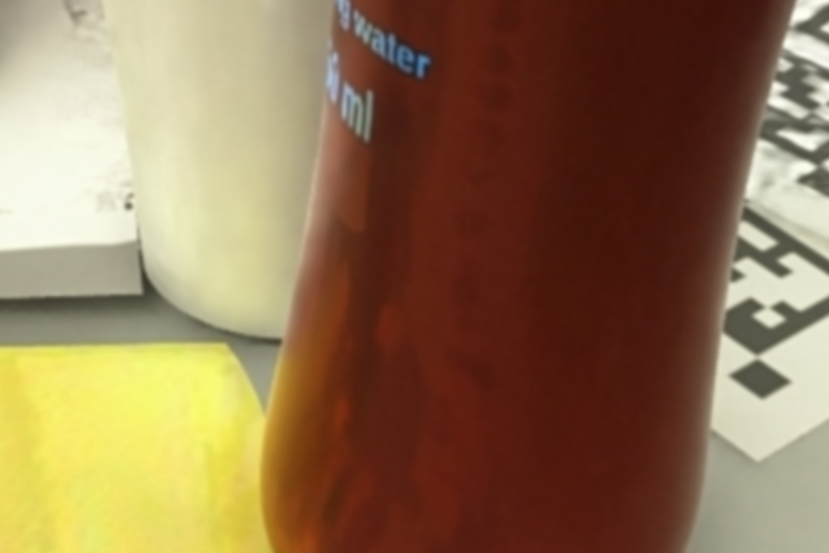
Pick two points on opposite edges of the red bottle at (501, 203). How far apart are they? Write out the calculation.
Actual size ≈ 6.2 cm
Opposite edges: (313, 181), (738, 232)
Apparent size = √((738 - 313)² + (232 - 181)²) = 428 px
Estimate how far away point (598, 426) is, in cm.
29.7
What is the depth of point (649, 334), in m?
0.291
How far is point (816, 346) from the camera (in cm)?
40.2
